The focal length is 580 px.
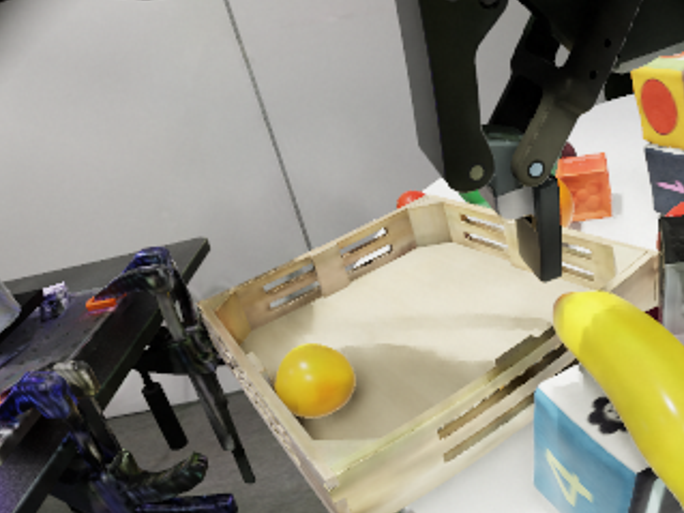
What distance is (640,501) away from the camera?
0.20 metres

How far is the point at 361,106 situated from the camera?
150.6cm

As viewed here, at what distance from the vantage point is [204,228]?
158.5 cm

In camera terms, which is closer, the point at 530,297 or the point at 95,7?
the point at 530,297

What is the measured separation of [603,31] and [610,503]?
0.19 metres

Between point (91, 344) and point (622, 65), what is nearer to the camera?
point (622, 65)

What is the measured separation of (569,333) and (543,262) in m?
0.11

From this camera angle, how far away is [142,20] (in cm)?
135.3

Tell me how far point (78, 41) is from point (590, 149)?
1.29m

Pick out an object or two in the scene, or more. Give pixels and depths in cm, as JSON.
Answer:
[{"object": "yellow banana", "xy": [663, 389], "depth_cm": 19.3}, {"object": "yellow orange toy peach", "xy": [301, 378], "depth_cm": 39.2}]

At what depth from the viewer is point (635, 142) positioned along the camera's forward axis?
0.72 m

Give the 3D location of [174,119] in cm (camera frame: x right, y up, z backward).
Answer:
(-44.7, 36.4, -146.2)

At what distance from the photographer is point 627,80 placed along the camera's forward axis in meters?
1.57

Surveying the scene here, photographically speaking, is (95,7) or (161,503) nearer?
(161,503)

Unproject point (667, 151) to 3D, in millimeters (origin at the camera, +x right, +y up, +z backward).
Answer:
(304, 84, -469)

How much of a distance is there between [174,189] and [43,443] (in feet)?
4.03

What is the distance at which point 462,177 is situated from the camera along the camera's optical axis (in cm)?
14.7

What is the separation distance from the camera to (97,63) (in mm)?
1380
